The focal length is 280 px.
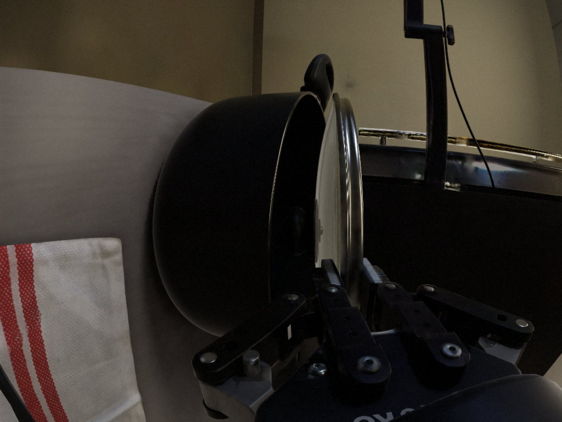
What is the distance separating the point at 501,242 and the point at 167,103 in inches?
24.09

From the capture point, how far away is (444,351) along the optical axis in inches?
2.51

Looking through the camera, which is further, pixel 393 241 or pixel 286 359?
pixel 393 241

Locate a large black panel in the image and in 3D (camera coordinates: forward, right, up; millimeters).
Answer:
(501, 176), at (433, 430, 68)

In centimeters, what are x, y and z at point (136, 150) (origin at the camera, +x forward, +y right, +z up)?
(18.1, -10.3, 4.3)

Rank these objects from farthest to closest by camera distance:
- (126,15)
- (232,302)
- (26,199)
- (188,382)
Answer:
1. (126,15)
2. (188,382)
3. (232,302)
4. (26,199)

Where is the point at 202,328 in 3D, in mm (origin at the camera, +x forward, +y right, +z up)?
(216, -65, -97)

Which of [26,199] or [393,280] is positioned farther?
[393,280]

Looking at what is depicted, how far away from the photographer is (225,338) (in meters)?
0.09

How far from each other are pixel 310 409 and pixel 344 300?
0.189 ft

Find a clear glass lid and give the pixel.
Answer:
[338,166]

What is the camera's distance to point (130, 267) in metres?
0.18

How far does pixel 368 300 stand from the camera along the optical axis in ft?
0.43

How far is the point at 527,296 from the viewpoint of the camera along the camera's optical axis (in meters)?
0.44

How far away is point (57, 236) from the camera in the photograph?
0.12 m

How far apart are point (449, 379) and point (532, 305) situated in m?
0.67

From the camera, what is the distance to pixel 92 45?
83.3 cm

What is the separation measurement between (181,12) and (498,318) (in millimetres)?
1828

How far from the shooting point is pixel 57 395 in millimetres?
107
